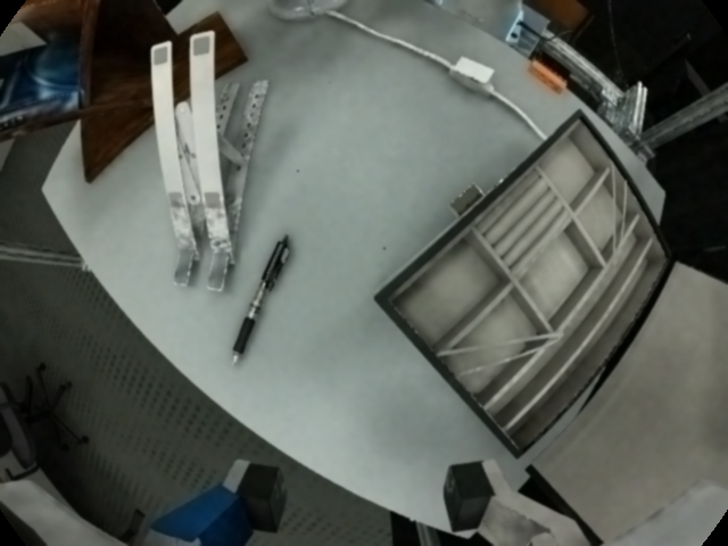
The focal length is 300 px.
Comparing how far the grey box near x=601, y=258 and the small orange block near x=545, y=73 are from the camera, the farther is the small orange block.
From the lens, the spot at x=563, y=346 is about 21 centimetres away.
The camera sees the laptop stand near x=203, y=184 at a depth of 24 centimetres.
From the lens, the white cord switch near x=469, y=74 is about 28 centimetres away.
